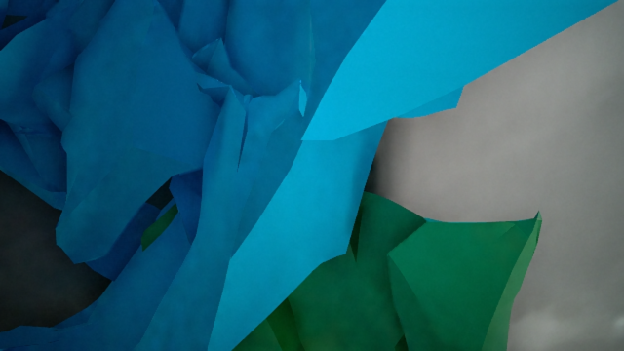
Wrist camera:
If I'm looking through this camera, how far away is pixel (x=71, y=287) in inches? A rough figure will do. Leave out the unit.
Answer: 4
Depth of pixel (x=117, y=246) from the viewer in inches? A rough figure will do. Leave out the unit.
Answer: 4
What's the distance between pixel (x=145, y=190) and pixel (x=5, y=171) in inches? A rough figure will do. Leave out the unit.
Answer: 1
